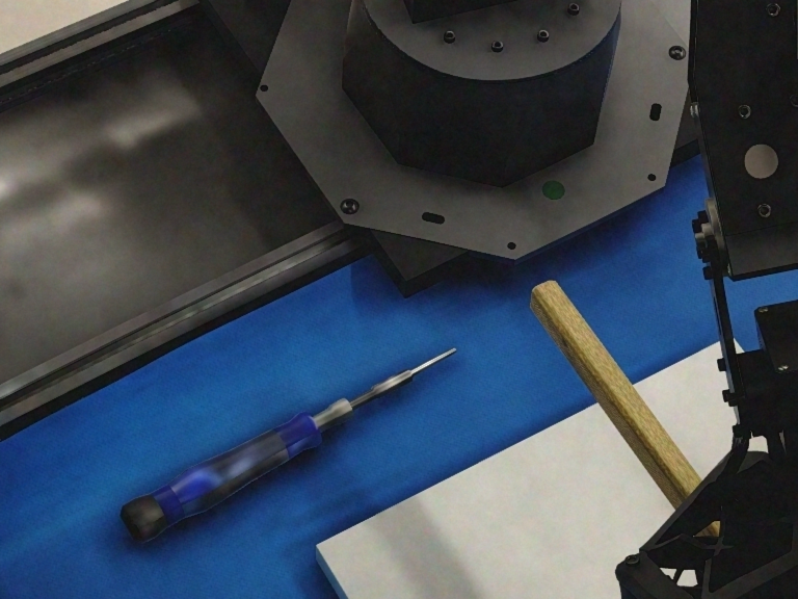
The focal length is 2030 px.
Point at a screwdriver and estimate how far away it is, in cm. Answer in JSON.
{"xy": [165, 503], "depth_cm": 89.1}
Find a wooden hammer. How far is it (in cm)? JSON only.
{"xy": [659, 467], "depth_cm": 79.8}
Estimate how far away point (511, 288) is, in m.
0.977
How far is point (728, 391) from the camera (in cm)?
68.0
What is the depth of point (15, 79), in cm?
101.2
